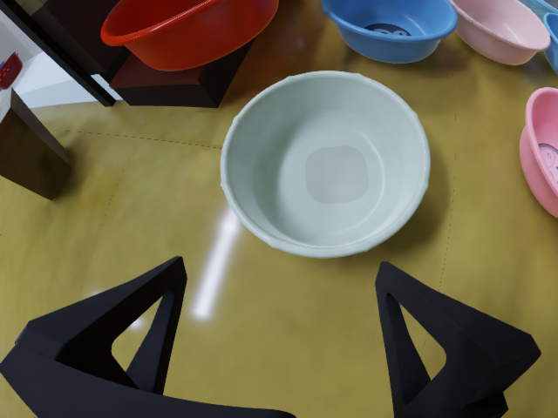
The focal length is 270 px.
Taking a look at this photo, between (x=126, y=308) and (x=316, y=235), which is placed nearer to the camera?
(x=126, y=308)

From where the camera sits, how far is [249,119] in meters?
0.490

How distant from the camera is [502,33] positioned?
552 millimetres

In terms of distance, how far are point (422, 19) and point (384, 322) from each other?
862mm

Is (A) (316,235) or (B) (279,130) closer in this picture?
(A) (316,235)

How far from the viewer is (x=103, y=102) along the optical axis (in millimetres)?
772

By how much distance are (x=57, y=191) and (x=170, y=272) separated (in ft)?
3.174

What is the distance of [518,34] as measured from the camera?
0.514 m

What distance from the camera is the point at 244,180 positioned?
0.495m

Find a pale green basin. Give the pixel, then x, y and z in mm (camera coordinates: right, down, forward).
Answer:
(336, 193), at (111, -29, 516)

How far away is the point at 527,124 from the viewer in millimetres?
350

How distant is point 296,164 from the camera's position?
55.5cm

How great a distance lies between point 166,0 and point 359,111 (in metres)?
0.689

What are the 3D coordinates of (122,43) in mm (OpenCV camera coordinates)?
(-309, -328, 410)

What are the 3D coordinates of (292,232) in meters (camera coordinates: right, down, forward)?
(0.025, 0.044, 0.499)

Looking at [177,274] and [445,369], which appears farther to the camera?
[177,274]

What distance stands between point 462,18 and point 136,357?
0.880m

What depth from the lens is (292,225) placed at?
0.511 metres
